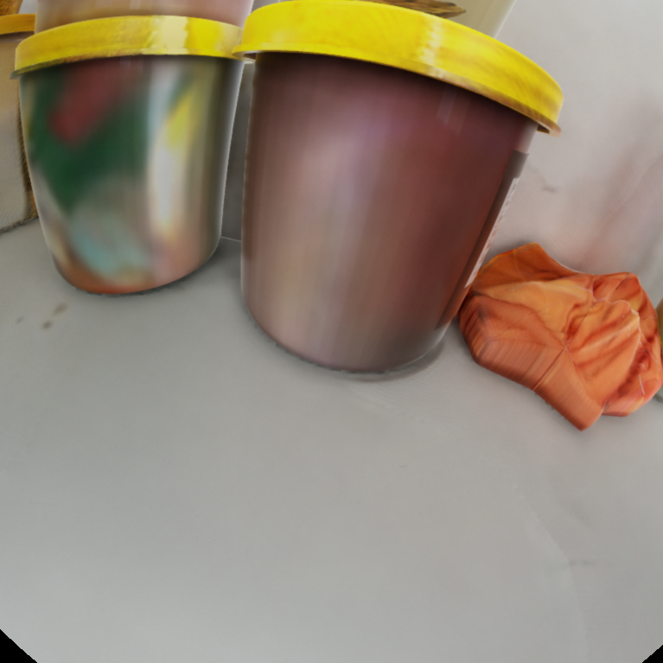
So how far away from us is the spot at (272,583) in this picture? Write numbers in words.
Seventy-nine millimetres.

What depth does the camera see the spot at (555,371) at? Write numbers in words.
One hundred forty-two millimetres.

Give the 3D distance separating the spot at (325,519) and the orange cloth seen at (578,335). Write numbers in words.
One hundred fifty-four millimetres.

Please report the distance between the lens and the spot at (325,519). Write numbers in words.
Ninety-nine millimetres.

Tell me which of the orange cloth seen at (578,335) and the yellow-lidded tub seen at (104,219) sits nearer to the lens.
The yellow-lidded tub.

